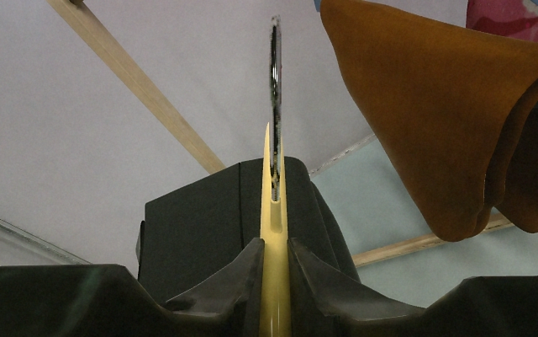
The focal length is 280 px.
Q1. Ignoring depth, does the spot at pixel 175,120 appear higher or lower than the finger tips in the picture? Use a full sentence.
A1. The spot at pixel 175,120 is higher in the picture.

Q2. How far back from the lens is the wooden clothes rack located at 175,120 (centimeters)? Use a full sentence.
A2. The wooden clothes rack located at 175,120 sits 31.4 cm from the camera.

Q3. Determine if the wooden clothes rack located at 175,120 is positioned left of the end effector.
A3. Yes

